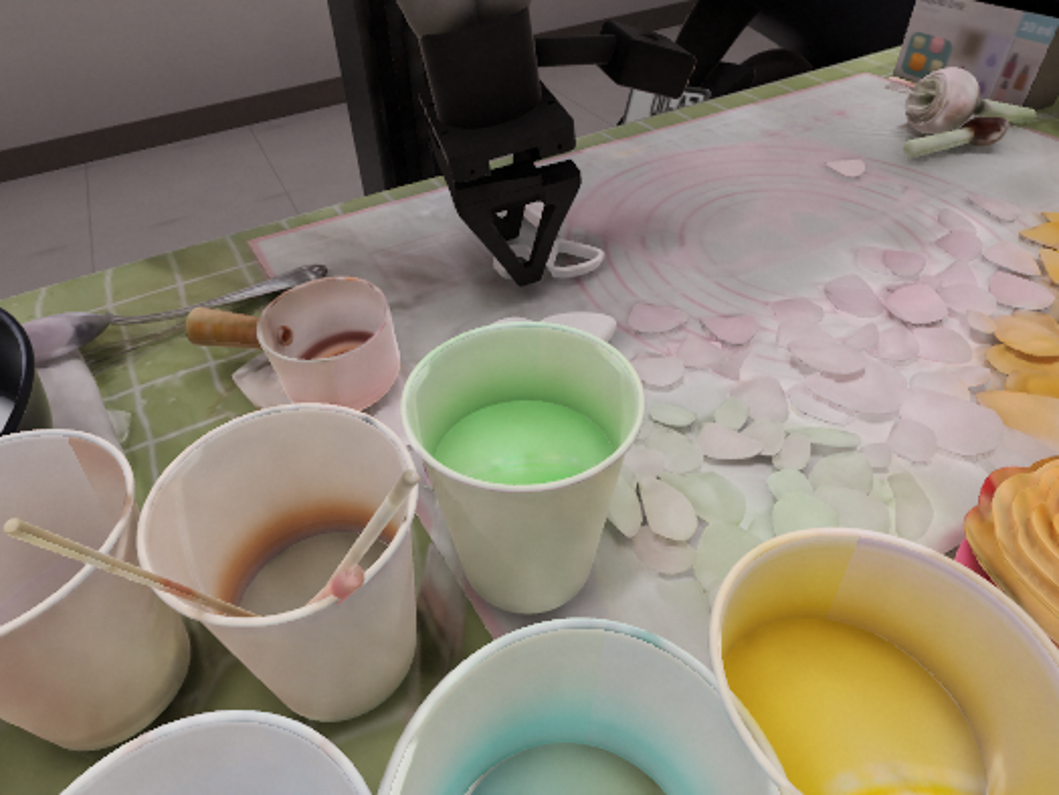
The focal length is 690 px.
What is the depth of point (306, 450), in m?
0.233
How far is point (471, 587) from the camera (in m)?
0.273
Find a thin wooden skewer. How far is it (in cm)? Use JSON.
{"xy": [15, 524], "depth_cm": 11.0}
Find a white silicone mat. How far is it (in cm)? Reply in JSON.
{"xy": [391, 241], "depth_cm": 47.4}
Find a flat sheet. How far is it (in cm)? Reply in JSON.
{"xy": [768, 185], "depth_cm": 50.9}
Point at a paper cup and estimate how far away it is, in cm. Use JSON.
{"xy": [506, 395], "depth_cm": 26.6}
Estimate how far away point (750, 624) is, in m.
0.194
